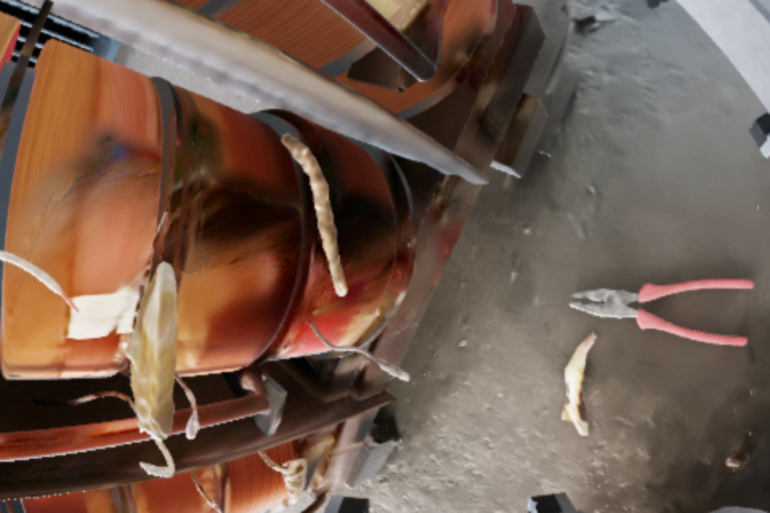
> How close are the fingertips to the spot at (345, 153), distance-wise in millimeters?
268 mm.
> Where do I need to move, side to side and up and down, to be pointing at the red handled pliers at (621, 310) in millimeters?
Right by 198 mm, then up by 49 mm.
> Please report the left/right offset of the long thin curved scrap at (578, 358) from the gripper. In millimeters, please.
Right by 156 mm.
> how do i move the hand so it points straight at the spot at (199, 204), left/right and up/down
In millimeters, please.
Left by 132 mm, then up by 131 mm.
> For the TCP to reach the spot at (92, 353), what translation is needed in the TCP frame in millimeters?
Left by 195 mm, then up by 46 mm, then forward by 21 mm.
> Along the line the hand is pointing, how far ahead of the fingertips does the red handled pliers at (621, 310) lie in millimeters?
271 mm.
